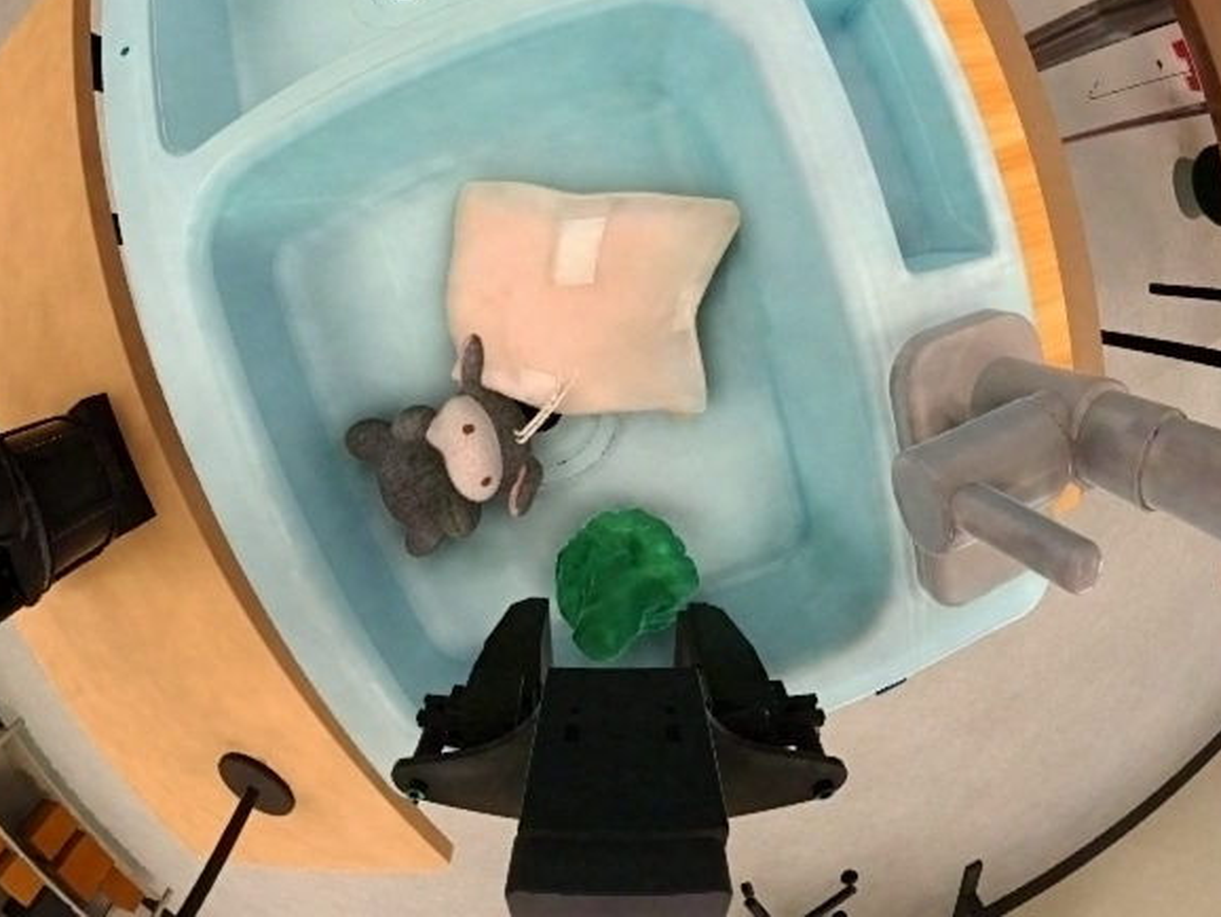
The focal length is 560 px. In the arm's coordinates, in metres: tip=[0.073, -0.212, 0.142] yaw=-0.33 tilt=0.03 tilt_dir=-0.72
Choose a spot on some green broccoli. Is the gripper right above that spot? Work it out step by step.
Green broccoli: pixel (624, 584)
Going straight down, the gripper lands at: (616, 571)
Error right in the image ≈ 0.001 m
Error up in the image ≈ 0.014 m (measured in the arm's xy plane; from this camera angle, the point appears below the landing spot)
Image right, in the arm's axes = (cos(yaw), sin(yaw)) = (cos(-0.33), sin(-0.33)) = (0.946, -0.324)
Image up, in the arm's axes = (-sin(yaw), cos(yaw)) = (0.324, 0.946)
Move = error right × image right + error up × image up = 0.001 × (0.946, -0.324) + 0.014 × (0.324, 0.946) = (0.005, 0.013) m
Target = tip + move = (0.073, -0.212) + (0.005, 0.013) = (0.078, -0.199) m
Distance to move = √(0.005² + 0.013²) = 0.014 m
Lined up (within 0.02 m)? 0.014 < 0.02, so yes
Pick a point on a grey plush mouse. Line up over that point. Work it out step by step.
Grey plush mouse: pixel (429, 487)
Going straight down, the gripper lands at: (616, 571)
Error right in the image ≈ -0.065 m
Error up in the image ≈ 0.040 m
Image right, in the arm's axes = (cos(yaw), sin(yaw)) = (cos(-0.33), sin(-0.33)) = (0.946, -0.324)
Image up, in the arm's axes = (-sin(yaw), cos(yaw)) = (0.324, 0.946)
Move = error right × image right + error up × image up = -0.065 × (0.946, -0.324) + 0.040 × (0.324, 0.946) = (-0.049, 0.059) m
Target = tip + move = (0.073, -0.212) + (-0.049, 0.059) = (0.024, -0.153) m
Distance to move = √((-0.049)² + 0.059²) = 0.077 m
Lined up before the move (within 0.02 m)? 0.077 ≥ 0.02, so no
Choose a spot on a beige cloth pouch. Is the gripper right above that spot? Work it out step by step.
Beige cloth pouch: pixel (598, 315)
Going straight down, the gripper lands at: (616, 571)
Error right in the image ≈ -0.006 m
Error up in the image ≈ 0.096 m
Image right, in the arm's axes = (cos(yaw), sin(yaw)) = (cos(-0.33), sin(-0.33)) = (0.946, -0.324)
Image up, in the arm's axes = (-sin(yaw), cos(yaw)) = (0.324, 0.946)
Move = error right × image right + error up × image up = -0.006 × (0.946, -0.324) + 0.096 × (0.324, 0.946) = (0.025, 0.093) m
Target = tip + move = (0.073, -0.212) + (0.025, 0.093) = (0.098, -0.119) m
Distance to move = √(0.025² + 0.093²) = 0.096 m
Lined up (within 0.02 m)? 0.096 ≥ 0.02, so no
